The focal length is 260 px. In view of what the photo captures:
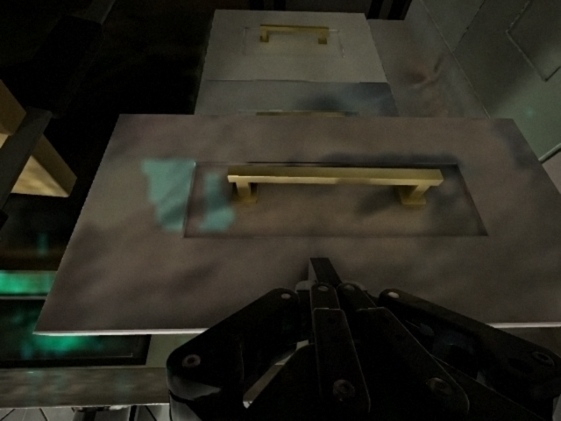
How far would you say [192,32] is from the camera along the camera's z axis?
603mm

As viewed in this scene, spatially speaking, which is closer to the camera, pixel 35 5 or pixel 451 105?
pixel 451 105

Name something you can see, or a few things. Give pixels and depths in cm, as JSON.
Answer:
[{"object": "drawer", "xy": [256, 35], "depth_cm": 59.9}]

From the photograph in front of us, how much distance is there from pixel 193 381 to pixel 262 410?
21 millimetres

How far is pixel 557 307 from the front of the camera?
0.167m

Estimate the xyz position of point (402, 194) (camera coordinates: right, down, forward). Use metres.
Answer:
(0.096, -0.013, 0.204)

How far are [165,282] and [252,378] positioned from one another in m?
0.095

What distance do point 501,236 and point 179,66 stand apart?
601 mm

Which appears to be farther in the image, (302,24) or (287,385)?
(302,24)

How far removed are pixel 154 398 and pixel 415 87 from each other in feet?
2.194

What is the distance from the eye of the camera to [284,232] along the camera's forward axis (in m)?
0.190

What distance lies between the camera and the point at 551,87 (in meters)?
0.308

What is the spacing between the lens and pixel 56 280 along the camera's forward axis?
0.166m

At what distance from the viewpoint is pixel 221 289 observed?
166 millimetres

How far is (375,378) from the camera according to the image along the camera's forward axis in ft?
0.250

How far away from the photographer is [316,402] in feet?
0.225

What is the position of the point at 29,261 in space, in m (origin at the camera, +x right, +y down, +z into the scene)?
(-0.322, 0.066, 0.335)
